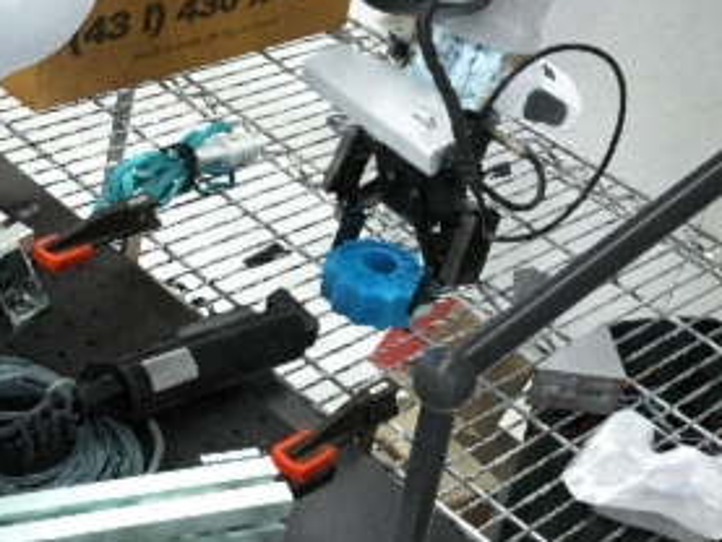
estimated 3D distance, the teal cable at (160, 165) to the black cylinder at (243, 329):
30.0 centimeters
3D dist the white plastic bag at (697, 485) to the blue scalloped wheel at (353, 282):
28.6 centimeters
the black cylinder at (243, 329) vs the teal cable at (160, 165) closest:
the black cylinder
